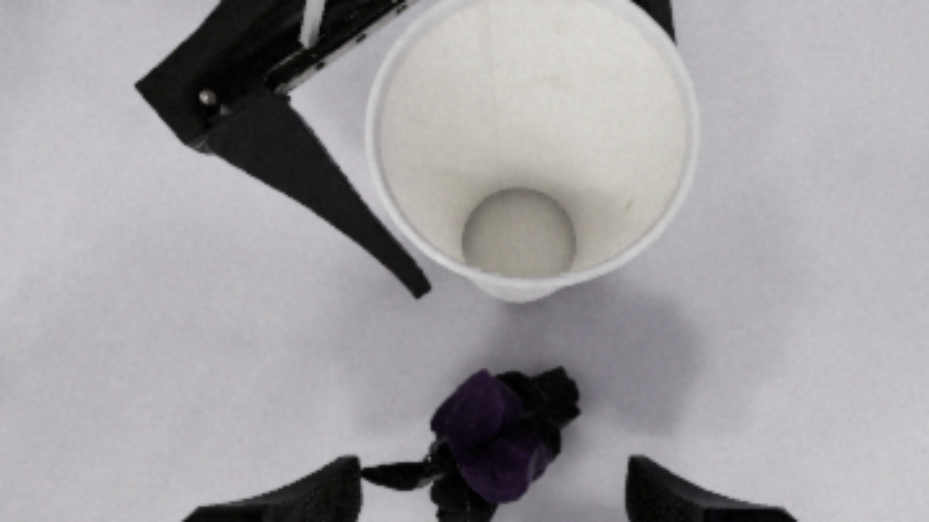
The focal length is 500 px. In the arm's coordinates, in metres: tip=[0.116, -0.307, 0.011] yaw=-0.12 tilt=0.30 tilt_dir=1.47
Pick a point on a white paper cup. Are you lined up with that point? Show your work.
White paper cup: at (582, 131)
Going straight down, the gripper lands at: (494, 475)
Error right in the picture ≈ 0.033 m
Error up in the picture ≈ 0.129 m
Picture right, in the arm's axes = (cos(yaw), sin(yaw)) = (cos(-0.12), sin(-0.12)) = (0.993, -0.120)
Picture up, in the arm's axes = (-sin(yaw), cos(yaw)) = (0.120, 0.993)
Move = error right * picture right + error up * picture up = 0.033 * (0.993, -0.120) + 0.129 * (0.120, 0.993) = (0.048, 0.124) m
Goal = tip + move = (0.116, -0.307) + (0.048, 0.124) = (0.164, -0.183) m
Distance to move = sqrt(0.048^2 + 0.124^2) = 0.133 m
Lined up (within 0.02 m)? 0.133 >= 0.02, so no
